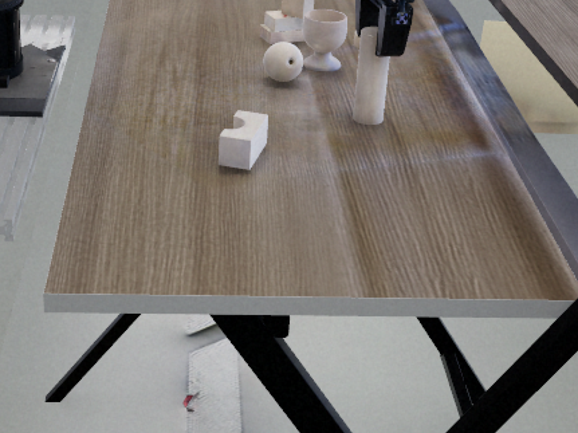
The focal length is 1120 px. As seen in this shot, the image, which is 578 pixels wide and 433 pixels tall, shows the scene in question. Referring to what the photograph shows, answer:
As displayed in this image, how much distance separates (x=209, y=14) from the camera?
4.523ft

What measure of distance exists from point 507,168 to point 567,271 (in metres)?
0.184

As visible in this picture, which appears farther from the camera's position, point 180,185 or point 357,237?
point 180,185

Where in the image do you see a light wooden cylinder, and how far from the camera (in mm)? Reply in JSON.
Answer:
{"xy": [368, 65], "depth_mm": 1079}

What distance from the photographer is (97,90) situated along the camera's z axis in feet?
3.748

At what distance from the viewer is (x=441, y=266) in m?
0.875

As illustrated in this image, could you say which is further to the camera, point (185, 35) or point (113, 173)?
point (185, 35)

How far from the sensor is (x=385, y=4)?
3.366 ft

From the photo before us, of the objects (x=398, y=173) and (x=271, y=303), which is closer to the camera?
(x=271, y=303)

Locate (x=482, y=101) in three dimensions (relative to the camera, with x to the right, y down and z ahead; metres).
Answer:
(0.201, -0.120, 1.168)

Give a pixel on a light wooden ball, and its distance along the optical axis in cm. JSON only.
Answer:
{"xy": [286, 59], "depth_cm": 116.8}

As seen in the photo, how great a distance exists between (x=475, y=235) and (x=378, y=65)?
0.234 meters

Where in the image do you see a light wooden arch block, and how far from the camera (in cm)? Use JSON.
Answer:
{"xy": [254, 140], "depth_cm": 99.5}

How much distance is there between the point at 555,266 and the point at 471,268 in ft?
0.229

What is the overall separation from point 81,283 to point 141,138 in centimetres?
25.7

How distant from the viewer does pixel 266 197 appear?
0.958m

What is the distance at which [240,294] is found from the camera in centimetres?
82.1

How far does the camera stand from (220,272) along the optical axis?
846 millimetres

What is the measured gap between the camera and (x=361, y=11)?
1090 mm

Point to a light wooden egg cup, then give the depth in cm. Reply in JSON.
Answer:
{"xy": [330, 36], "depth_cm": 120.3}

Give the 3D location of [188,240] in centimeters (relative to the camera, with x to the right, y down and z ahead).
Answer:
(-7.9, 1.9, 88.5)
